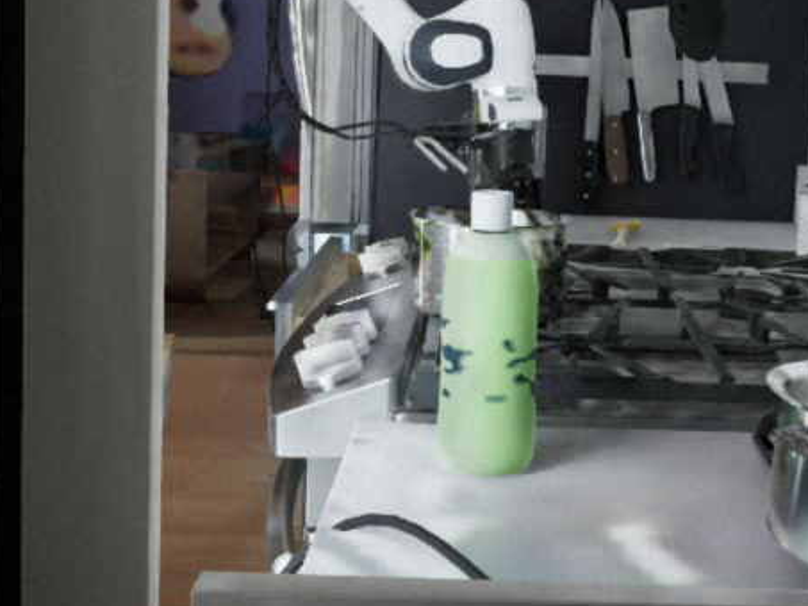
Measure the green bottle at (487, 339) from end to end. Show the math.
Actual size ≈ 20.6 cm
Edges: (484, 475), (492, 190)
Apparent size = √((492 − 484)² + (475 − 190)²) = 285 px
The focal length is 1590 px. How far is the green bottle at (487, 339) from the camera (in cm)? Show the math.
Depth = focal length × actual size ÷ apparent size = 1590 × 20.6 ÷ 285 = 114.9 cm
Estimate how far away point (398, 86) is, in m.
2.704
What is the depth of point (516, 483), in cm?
114.0
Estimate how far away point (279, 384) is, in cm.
142.9
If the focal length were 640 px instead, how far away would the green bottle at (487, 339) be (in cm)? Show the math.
Depth = focal length × actual size ÷ apparent size = 640 × 20.6 ÷ 285 = 46.3 cm
